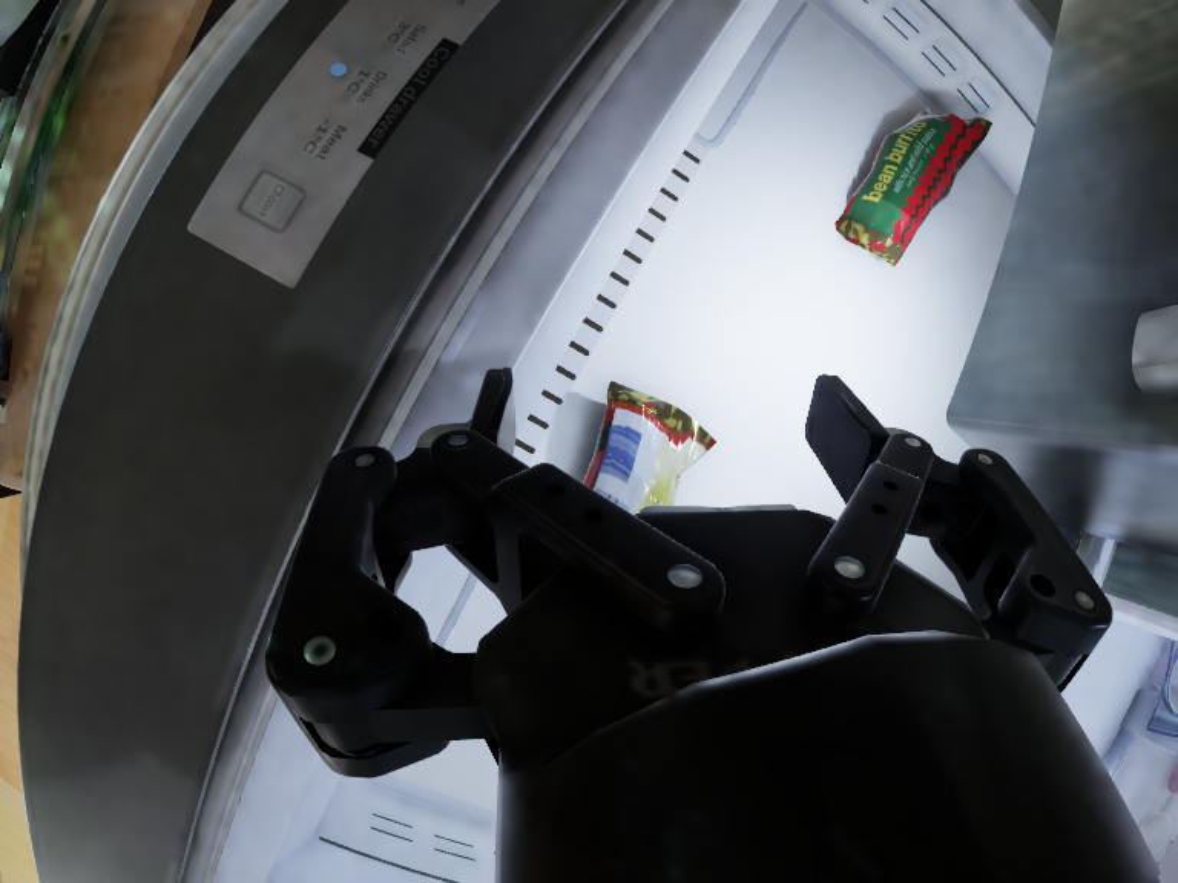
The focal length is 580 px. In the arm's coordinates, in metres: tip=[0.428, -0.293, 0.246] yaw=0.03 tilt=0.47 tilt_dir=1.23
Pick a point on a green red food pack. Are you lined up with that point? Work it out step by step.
Green red food pack: at (916, 164)
Going straight down, the gripper lands at: (559, 382)
Error right in the picture ~ 0.246 m
Error up in the picture ~ 0.164 m
Picture right, in the arm's axes = (cos(yaw), sin(yaw)) = (cos(0.03), sin(0.03)) = (1.000, 0.030)
Picture up, in the arm's axes = (-sin(yaw), cos(yaw)) = (-0.030, 1.000)
Move = error right * picture right + error up * picture up = 0.246 * (1.000, 0.030) + 0.164 * (-0.030, 1.000) = (0.241, 0.171) m
Target = tip + move = (0.428, -0.293) + (0.241, 0.171) = (0.669, -0.122) m
Distance to move = sqrt(0.241**2 + 0.171**2) = 0.296 m
Lined up (within 0.02 m)? 0.296 >= 0.02, so no
